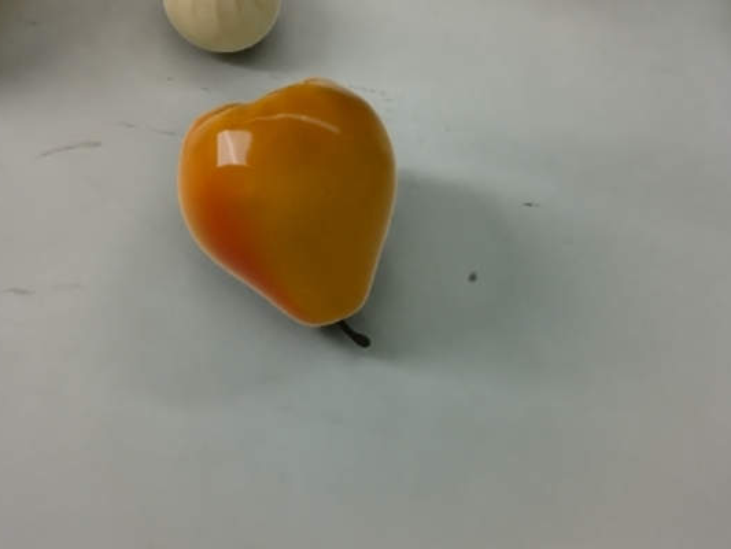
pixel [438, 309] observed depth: 413 mm
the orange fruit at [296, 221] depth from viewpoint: 352 mm
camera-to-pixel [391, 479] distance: 378 mm
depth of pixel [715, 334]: 426 mm
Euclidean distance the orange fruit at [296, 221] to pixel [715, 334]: 190 mm
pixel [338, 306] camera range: 378 mm
